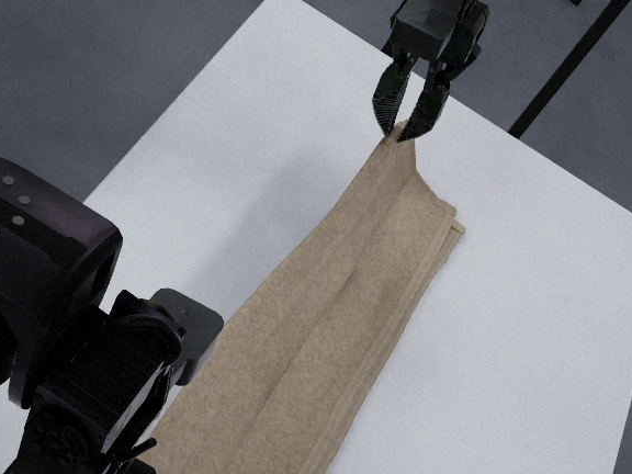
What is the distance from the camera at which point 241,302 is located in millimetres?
1192

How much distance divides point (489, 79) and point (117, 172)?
1964mm

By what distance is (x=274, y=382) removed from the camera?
1.124 m

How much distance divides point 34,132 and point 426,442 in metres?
1.348

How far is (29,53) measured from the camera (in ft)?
7.931

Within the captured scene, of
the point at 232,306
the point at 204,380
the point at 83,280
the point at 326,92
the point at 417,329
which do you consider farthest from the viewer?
the point at 326,92

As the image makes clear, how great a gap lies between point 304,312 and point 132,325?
21.21 inches

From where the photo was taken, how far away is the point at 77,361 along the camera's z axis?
2.010 feet

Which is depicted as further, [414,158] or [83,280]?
[414,158]

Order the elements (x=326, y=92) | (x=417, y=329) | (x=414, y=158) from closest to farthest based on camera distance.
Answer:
1. (x=417, y=329)
2. (x=414, y=158)
3. (x=326, y=92)

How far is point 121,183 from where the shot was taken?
1224 mm

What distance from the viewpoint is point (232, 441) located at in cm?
105.3

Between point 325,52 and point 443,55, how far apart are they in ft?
1.159

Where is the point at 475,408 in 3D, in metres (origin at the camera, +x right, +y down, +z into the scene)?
(0.163, 0.175, 1.233)

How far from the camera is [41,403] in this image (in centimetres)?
60.2

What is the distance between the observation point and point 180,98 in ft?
4.403

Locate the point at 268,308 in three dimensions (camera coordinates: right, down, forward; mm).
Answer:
(-44, 67, 1115)

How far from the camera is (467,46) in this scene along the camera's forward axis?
1160 millimetres

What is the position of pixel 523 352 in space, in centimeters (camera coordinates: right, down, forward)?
(22.6, 12.6, 131.5)

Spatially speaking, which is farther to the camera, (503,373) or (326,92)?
(326,92)

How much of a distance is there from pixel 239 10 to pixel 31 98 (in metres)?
0.645

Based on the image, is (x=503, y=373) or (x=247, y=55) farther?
(x=247, y=55)
